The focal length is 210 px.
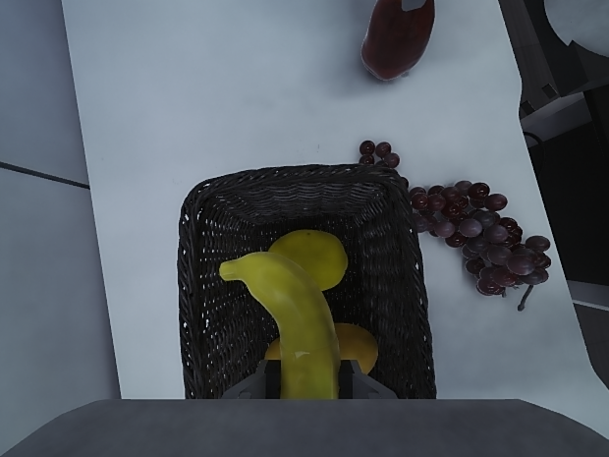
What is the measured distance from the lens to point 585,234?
0.37 meters

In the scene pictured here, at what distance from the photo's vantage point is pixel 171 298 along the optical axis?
0.854ft

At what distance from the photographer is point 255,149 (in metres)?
0.27

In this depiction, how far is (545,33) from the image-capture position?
0.814ft

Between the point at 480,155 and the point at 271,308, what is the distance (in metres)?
0.32

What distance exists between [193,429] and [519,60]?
5.810 feet

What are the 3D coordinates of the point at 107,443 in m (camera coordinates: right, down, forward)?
(-0.065, 0.071, 0.069)

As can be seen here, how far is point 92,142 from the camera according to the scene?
0.903 ft

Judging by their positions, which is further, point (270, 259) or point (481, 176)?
point (481, 176)

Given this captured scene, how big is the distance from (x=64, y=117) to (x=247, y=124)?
0.23 m

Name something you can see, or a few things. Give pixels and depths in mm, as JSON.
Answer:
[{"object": "yellow banana", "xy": [299, 367], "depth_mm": 109}]

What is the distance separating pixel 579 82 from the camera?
23.2cm

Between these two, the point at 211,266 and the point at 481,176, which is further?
the point at 481,176

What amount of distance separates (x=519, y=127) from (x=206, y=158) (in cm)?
41.1

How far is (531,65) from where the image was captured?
1.05 meters

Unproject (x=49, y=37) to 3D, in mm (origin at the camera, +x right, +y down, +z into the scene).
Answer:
(-327, -244, 270)

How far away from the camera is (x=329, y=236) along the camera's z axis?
8.21 inches

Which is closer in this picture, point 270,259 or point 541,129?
point 270,259
